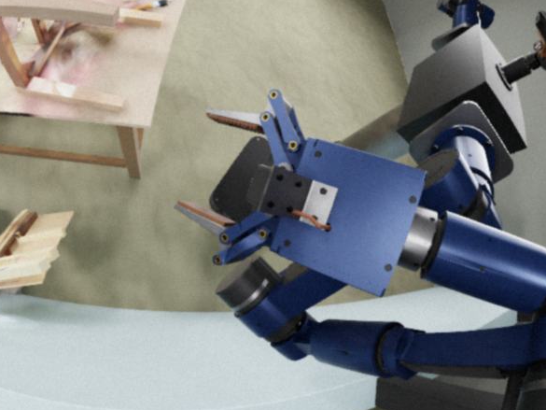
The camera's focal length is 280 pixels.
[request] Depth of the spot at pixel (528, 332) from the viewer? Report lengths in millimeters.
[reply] approx. 118 millimeters
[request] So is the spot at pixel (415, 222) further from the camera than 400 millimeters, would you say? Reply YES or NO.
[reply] NO
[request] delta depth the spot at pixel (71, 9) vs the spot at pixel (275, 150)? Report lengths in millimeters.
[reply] approx. 196 millimeters
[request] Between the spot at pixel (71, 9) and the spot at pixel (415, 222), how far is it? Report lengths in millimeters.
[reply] approx. 710 millimeters
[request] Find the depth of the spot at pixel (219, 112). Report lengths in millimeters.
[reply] approx. 223 millimeters
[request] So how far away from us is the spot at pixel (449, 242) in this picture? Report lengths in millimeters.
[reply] approx. 140 millimeters
